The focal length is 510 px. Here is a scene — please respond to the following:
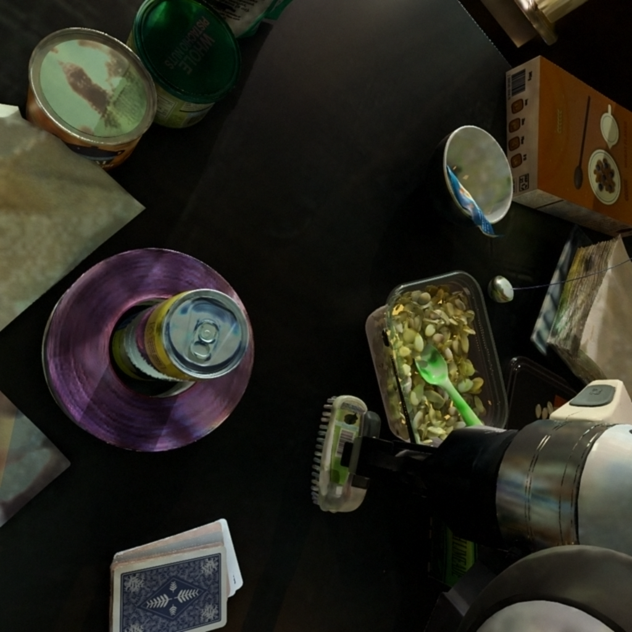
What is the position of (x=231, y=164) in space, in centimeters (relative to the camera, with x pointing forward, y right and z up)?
(48.6, -8.1, 14.5)

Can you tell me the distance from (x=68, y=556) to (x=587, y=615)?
0.368 metres

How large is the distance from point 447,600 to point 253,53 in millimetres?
500

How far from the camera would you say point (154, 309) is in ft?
1.061

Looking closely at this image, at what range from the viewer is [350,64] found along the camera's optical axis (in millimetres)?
580

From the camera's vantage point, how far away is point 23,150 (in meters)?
0.356

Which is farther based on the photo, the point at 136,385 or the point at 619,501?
the point at 136,385

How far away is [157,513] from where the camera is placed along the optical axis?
0.417 meters

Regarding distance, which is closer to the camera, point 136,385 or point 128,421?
point 128,421

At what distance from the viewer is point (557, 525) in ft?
0.805

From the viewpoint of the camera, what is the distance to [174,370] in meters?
0.300

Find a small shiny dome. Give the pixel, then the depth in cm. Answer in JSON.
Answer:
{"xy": [496, 286], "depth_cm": 64.1}

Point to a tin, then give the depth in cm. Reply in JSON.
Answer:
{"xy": [51, 123], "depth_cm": 35.4}

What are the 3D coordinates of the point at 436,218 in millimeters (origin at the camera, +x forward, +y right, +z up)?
(628, 149, 121)

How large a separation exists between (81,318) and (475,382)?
41.6 cm

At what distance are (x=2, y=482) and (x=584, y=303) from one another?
26.09 inches

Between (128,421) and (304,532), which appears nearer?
(128,421)

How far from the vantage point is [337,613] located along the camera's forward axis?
0.497 meters

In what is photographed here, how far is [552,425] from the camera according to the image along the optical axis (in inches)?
11.21
